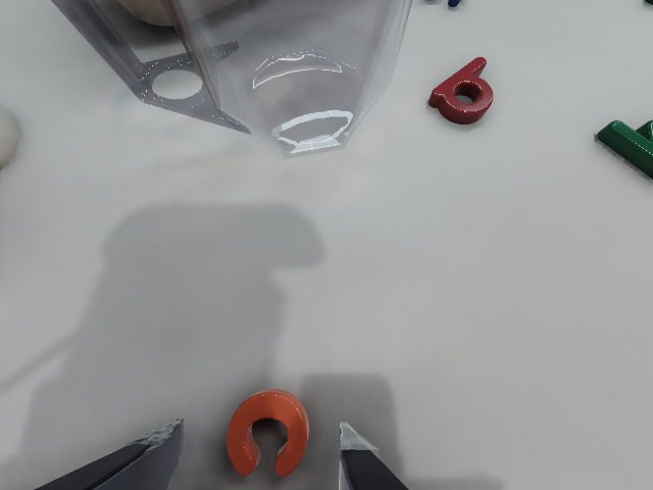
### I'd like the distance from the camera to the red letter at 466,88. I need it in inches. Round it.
The red letter at 466,88 sits about 5 in away.

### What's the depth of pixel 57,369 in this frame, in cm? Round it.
I'd say 9 cm.

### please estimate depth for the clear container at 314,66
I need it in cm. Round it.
The clear container at 314,66 sits about 7 cm away.

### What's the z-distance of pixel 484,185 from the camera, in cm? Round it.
11 cm, roughly.

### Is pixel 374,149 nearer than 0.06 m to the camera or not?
No

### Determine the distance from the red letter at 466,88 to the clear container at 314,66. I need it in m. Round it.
0.09 m or so.

